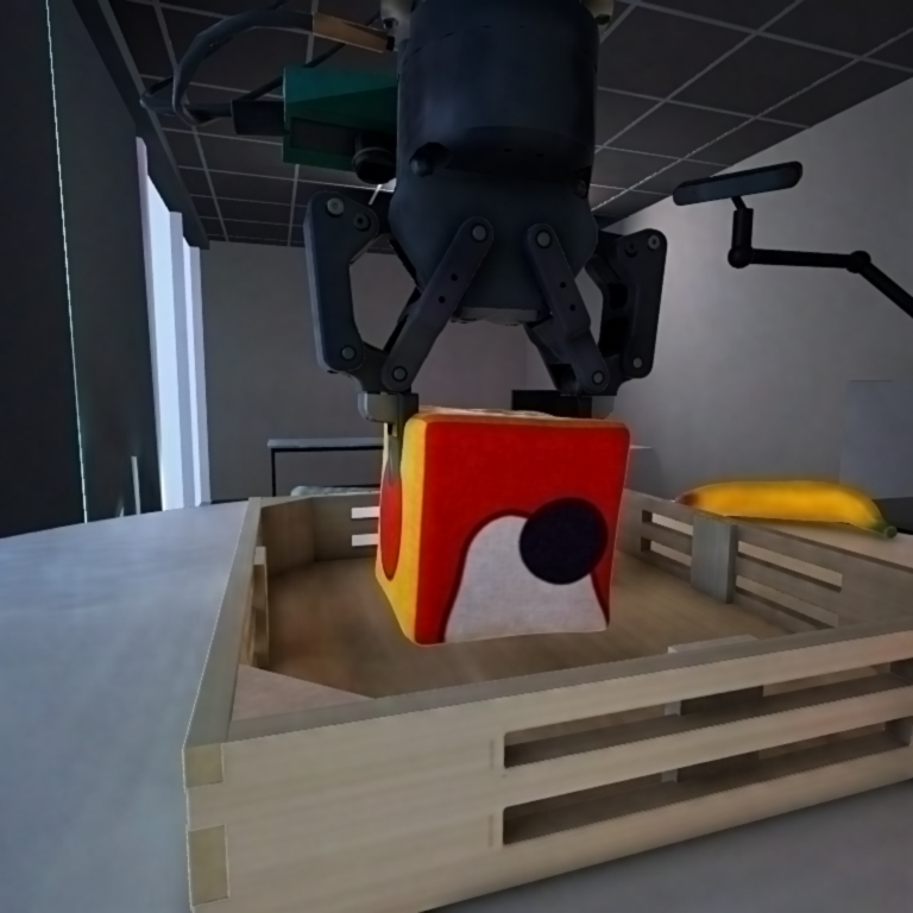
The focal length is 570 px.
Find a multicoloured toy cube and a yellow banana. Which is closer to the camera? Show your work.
Multicoloured toy cube: at (480, 493), depth ~ 18.9 cm
Yellow banana: at (738, 499), depth ~ 58.1 cm
Compare the depths: 18.9 < 58.1
Closer: multicoloured toy cube
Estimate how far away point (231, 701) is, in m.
0.138
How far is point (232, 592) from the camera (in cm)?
21.3
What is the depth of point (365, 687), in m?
0.239
